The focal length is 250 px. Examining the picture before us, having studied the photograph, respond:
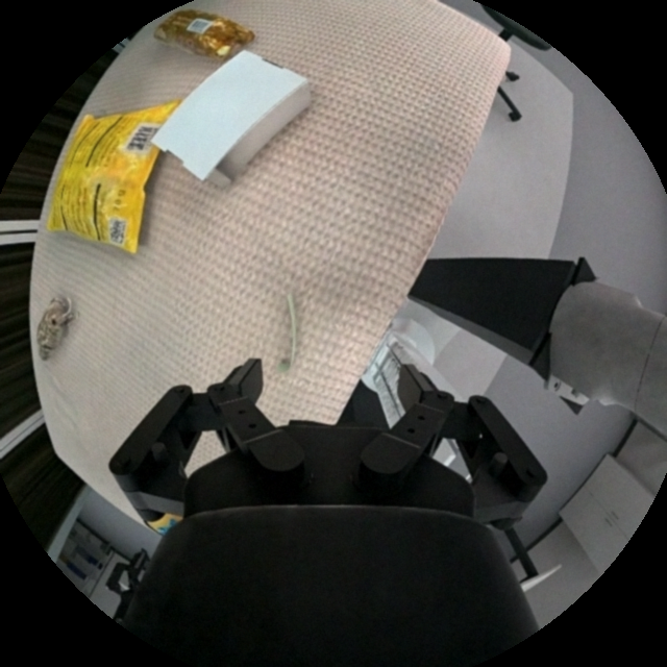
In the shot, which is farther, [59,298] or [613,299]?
[59,298]

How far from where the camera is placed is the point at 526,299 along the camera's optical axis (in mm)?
279

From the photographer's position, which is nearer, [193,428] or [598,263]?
[193,428]

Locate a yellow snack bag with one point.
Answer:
(89, 210)

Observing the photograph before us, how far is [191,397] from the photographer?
94mm

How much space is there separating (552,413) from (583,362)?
1532mm

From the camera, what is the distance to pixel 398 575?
0.053ft

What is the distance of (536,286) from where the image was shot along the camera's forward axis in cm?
26.8

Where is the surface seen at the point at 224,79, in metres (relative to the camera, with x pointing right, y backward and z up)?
(-0.099, -0.125, 0.231)

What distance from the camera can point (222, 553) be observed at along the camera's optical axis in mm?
19

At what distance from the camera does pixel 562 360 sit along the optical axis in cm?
21.2

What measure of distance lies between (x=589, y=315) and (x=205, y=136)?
1.388ft

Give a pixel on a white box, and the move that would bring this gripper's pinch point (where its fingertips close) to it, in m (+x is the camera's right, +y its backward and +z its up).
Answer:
(224, 115), offset (-0.090, 0.015, 0.209)

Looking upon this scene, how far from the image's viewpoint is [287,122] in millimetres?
173

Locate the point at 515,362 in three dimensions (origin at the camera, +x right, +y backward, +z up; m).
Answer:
(0.899, -0.998, -0.142)

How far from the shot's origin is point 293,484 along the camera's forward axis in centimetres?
5.4

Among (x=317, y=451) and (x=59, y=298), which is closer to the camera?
(x=317, y=451)

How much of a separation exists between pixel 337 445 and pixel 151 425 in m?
0.066

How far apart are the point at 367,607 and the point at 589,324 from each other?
1.067 ft
